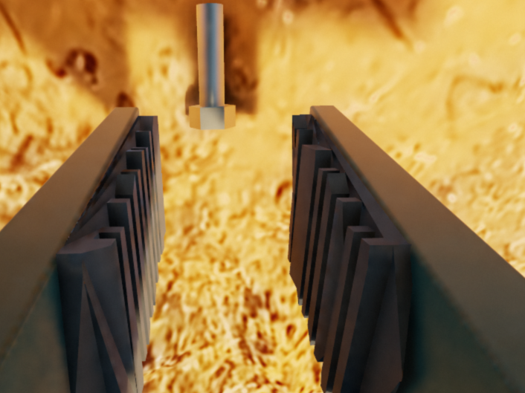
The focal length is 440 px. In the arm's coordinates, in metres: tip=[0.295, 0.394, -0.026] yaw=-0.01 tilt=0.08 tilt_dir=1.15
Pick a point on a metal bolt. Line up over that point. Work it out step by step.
Metal bolt: at (208, 67)
Going straight down, the gripper lands at: (216, 124)
Gap right in the image: about -0.002 m
Gap up in the image: about 0.015 m
Image right, in the arm's axes = (cos(yaw), sin(yaw)) = (cos(-0.01), sin(-0.01)) = (1.000, -0.010)
Image up, in the arm's axes = (-sin(yaw), cos(yaw)) = (0.010, 1.000)
Move = gap right * image right + gap up * image up = -0.002 * (1.000, -0.010) + 0.015 * (0.010, 1.000) = (-0.002, 0.015) m
New position = tip + move = (0.295, 0.394) + (-0.002, 0.015) = (0.293, 0.409) m
Distance to move = sqrt((-0.002)^2 + 0.015^2) = 0.015 m
Lined up before moving (within 0.02 m)? 0.015 < 0.02, so yes
